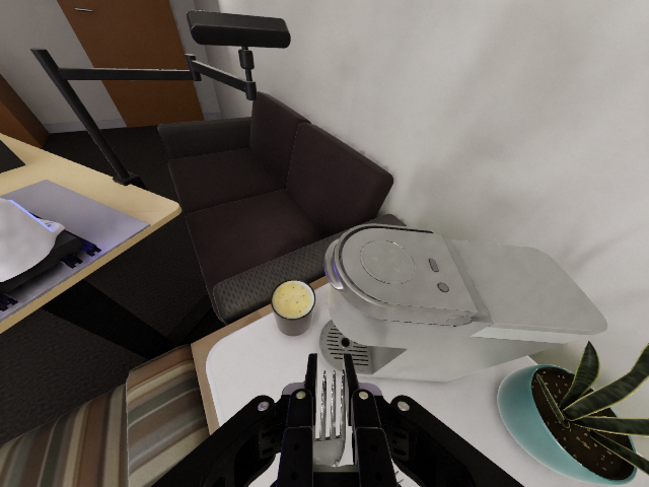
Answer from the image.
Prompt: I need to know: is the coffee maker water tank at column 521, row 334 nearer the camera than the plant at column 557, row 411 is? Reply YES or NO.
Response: YES

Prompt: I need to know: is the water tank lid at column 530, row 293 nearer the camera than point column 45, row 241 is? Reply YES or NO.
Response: YES

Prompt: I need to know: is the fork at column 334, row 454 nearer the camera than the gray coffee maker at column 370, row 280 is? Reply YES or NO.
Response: YES

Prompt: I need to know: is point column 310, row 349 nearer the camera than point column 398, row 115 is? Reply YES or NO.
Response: YES

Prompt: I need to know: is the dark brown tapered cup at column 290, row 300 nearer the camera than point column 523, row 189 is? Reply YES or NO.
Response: YES

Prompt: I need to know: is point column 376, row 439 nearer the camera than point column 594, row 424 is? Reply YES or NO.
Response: YES

